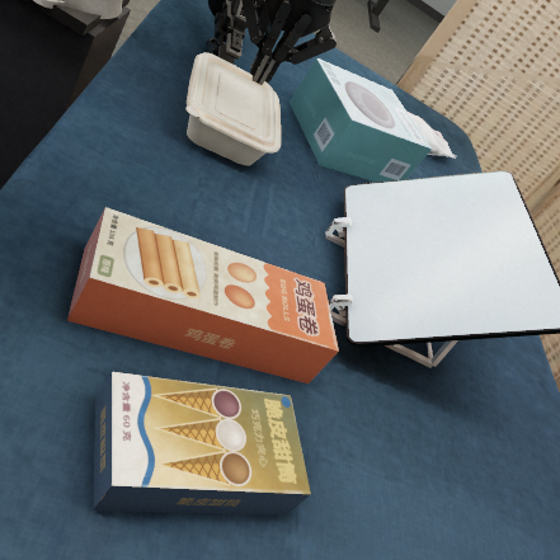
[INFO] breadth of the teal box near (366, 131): 9.2 inches
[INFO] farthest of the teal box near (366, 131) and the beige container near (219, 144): The teal box
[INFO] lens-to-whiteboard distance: 28.5 inches
